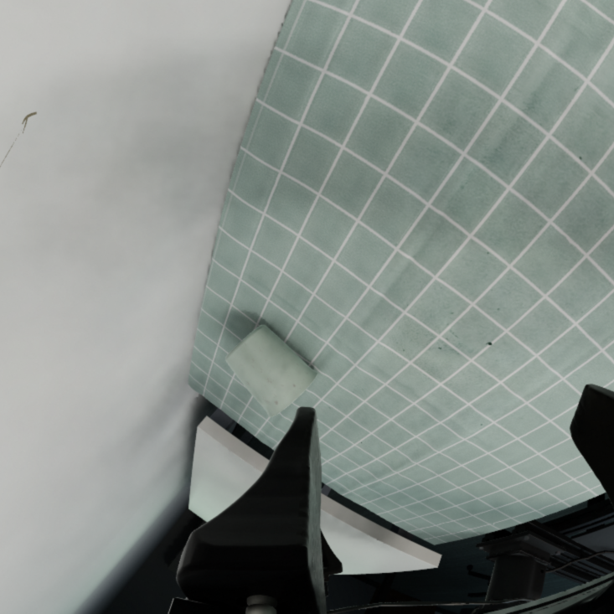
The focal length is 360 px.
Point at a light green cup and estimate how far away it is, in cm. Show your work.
Location: (265, 363)
Edges: (240, 341), (297, 398)
Size in pixels = √((297 - 240)² + (398 - 341)²) = 81 px
Real size ≈ 8.3 cm
Distance from the camera = focal length · real size / size in pixels = 360 · 8.3 / 81 = 36.9 cm
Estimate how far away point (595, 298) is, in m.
0.220
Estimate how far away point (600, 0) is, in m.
0.117
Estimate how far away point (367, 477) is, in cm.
50.3
